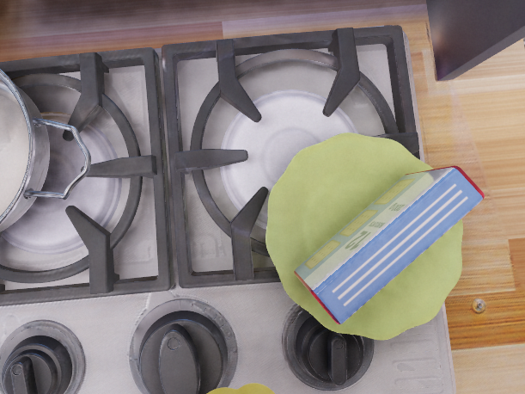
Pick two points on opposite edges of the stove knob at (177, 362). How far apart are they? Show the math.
True size ≈ 4.7 cm
Opposite edges: (148, 392), (215, 325)
Apparent size = √((215 − 148)² + (392 − 325)²) = 95 px
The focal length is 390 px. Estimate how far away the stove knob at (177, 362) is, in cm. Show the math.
Distance from the camera = focal length × true size / apparent size = 390 × 4.7 / 95 = 19.3 cm
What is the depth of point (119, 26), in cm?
24.4
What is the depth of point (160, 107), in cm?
22.0
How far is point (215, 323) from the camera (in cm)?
21.3
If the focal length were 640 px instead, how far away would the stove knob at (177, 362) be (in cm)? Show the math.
Distance from the camera = focal length × true size / apparent size = 640 × 4.7 / 95 = 31.7 cm
